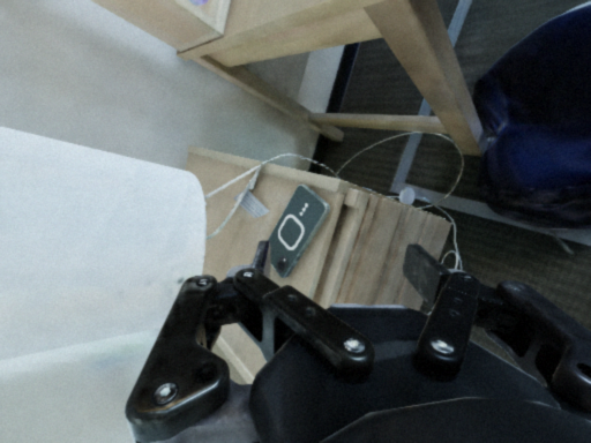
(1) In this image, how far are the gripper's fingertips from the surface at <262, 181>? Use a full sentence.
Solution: The gap from the gripper tips to the surface at <262, 181> is around 33.0 cm.
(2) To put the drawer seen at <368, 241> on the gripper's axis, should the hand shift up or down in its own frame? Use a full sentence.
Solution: In the end effector's frame, the vertical direction toward the drawer seen at <368, 241> is down.
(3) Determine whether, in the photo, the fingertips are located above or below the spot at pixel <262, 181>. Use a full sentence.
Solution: The fingertips appear below the spot at pixel <262, 181> in the photo.
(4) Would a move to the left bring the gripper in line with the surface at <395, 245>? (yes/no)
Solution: no
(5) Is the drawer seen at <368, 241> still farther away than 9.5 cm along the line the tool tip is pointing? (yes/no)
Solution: yes
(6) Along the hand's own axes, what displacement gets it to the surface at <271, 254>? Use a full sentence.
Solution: My fingers reach the surface at <271, 254> once I move 6.6 cm to the left, 12.2 cm down and 22.7 cm forward.
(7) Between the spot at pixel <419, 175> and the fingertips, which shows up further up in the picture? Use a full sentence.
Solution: The spot at pixel <419, 175> is further up in the picture.
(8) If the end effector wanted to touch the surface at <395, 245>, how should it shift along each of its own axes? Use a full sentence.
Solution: The hand-frame displacement from the fingertips to the surface at <395, 245> is 18.2 cm to the right, 14.5 cm down and 31.2 cm forward.
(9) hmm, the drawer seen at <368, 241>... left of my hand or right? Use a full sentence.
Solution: Aligning the TCP with the drawer seen at <368, 241> requires a shift to the right.
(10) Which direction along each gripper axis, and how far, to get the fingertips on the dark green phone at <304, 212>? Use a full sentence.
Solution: In the end effector's own frame, reaching the dark green phone at <304, 212> takes a move of 1.2 cm to the left, 4.2 cm down and 21.0 cm forward.
